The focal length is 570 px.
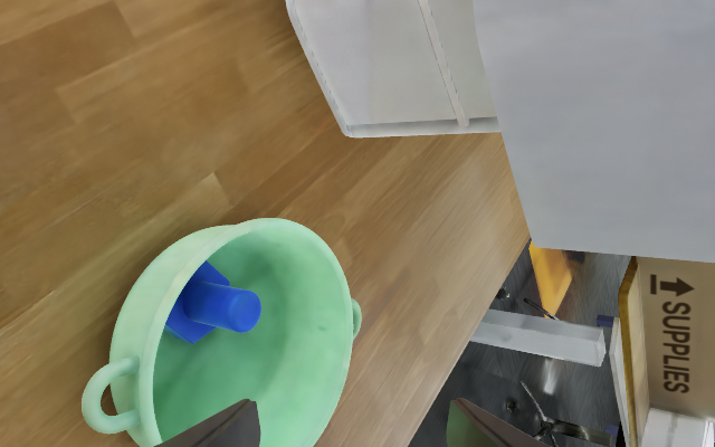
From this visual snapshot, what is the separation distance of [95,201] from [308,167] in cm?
16.3

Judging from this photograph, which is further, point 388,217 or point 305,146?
point 388,217

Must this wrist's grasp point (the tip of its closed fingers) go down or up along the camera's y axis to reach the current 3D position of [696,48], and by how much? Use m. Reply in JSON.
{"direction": "up", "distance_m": 0.077}

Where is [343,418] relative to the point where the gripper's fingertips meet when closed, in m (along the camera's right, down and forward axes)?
(-0.011, 0.121, 0.350)

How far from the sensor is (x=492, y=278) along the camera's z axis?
2.241 ft

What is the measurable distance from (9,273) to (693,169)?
10.86 inches

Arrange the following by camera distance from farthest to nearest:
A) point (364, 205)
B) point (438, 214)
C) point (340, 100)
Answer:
point (438, 214) → point (364, 205) → point (340, 100)

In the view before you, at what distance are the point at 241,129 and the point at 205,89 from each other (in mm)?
36

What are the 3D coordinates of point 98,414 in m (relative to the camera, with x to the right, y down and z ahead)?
(-0.115, 0.085, 0.254)

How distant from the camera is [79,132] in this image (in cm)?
28.6

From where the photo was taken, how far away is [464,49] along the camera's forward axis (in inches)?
10.99

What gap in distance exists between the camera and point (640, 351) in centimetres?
133.1

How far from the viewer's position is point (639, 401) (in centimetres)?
135.2

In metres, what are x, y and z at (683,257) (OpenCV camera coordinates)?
(0.090, 0.009, 0.158)

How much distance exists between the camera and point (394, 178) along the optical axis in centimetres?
50.9

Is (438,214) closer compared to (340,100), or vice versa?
(340,100)

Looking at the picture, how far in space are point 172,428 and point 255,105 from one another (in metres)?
0.207

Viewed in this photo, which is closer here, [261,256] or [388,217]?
[261,256]

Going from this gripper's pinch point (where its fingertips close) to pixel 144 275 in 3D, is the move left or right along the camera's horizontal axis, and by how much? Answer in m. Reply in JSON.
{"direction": "left", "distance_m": 0.111}

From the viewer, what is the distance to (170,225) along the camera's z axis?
1.082 feet

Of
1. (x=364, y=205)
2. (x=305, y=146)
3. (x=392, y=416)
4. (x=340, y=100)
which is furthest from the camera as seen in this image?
(x=392, y=416)

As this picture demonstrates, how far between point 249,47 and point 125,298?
176 mm

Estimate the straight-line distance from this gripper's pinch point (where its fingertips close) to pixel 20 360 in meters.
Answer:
0.221

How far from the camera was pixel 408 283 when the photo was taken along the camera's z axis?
536 mm

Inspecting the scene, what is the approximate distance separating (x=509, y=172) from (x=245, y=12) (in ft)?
1.437

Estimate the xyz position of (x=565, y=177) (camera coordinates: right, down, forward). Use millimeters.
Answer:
(58, -13, 159)

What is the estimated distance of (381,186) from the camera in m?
0.493
